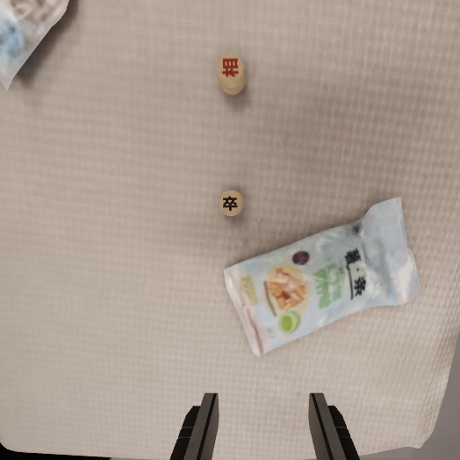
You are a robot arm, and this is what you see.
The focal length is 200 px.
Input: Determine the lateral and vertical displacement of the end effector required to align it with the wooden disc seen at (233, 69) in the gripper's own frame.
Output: Left 1.0 inches, up 8.8 inches.
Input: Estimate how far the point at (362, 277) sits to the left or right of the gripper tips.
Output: Right 4.1 inches.
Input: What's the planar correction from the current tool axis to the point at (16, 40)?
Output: Left 8.3 inches, up 9.8 inches.
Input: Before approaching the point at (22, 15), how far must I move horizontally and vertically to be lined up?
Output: Left 7.9 inches, up 10.5 inches.
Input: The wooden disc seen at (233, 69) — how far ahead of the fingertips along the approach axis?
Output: About 4.2 inches.
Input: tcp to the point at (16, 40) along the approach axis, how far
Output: About 4.4 inches.
